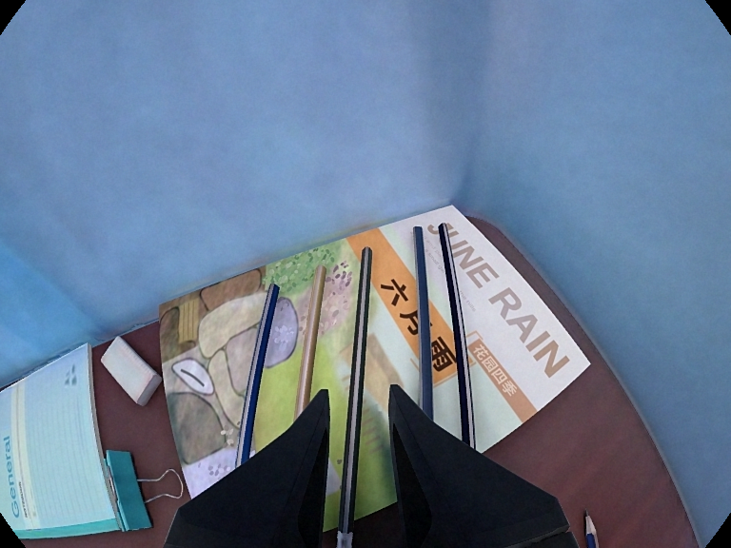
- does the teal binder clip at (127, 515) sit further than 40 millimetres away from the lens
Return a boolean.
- True
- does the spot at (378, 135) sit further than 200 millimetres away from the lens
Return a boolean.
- False
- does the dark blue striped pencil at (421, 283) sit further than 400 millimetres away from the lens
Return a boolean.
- False
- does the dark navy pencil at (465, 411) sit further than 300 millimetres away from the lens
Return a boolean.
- False
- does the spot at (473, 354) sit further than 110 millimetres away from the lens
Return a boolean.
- True
